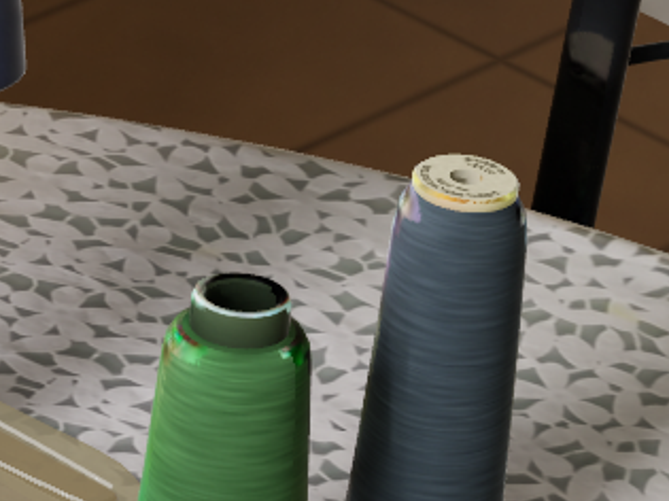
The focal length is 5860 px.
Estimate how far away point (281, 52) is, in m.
3.476
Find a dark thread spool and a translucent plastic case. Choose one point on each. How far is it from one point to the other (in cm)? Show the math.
Dark thread spool: pixel (461, 264), depth ~ 154.9 cm
Translucent plastic case: pixel (54, 499), depth ~ 161.3 cm
Difference in the image plane ~ 12.5 cm
Depth difference = 161.3 - 154.9 = 6.4 cm
Total distance = sqrt(difference in the image plane**2 + depth difference**2) = sqrt(12.5**2 + 6.4**2) = 14.0 cm
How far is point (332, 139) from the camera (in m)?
3.389
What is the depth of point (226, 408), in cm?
151.4
